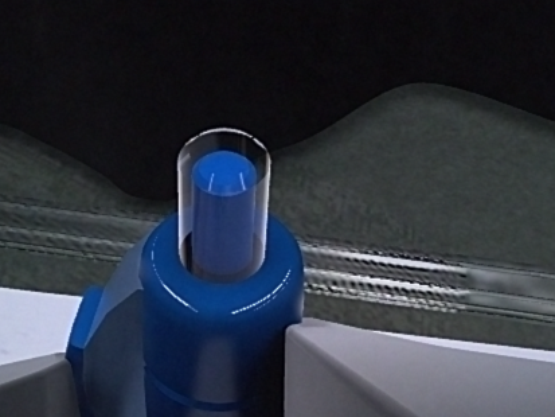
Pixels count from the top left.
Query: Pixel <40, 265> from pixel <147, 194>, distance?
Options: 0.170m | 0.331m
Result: 0.170m
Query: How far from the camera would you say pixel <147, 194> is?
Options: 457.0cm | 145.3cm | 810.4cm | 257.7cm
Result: 145.3cm
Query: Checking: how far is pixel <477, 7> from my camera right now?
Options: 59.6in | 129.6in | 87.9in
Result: 59.6in
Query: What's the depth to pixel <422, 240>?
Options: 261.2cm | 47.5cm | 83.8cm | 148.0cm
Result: 148.0cm
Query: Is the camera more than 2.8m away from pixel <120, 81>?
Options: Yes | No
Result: No
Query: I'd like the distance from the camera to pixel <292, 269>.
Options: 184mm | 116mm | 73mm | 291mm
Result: 73mm
